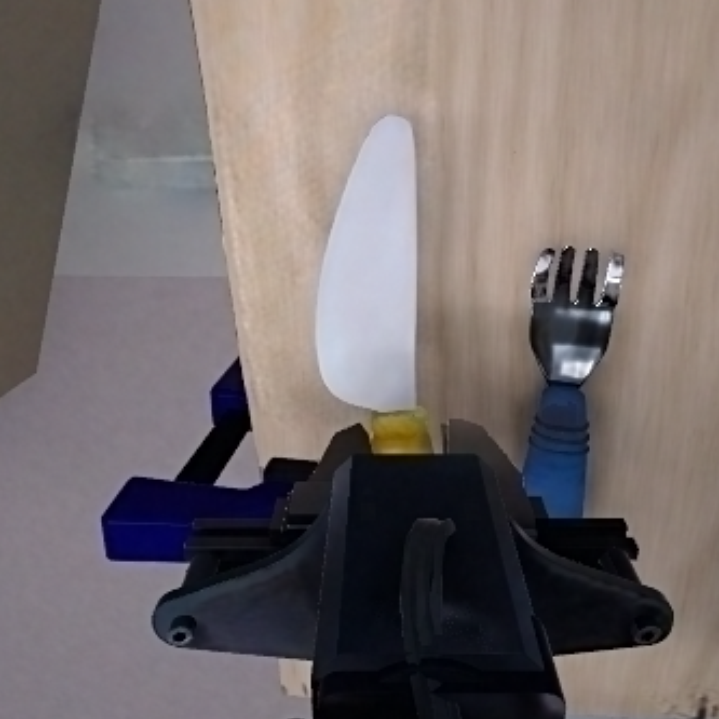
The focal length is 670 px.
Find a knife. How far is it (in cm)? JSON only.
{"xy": [374, 201], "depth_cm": 16.1}
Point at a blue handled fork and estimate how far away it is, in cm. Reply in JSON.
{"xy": [558, 463], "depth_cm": 20.9}
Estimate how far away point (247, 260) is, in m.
0.220
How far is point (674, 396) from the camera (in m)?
0.215
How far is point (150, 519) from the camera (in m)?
0.215
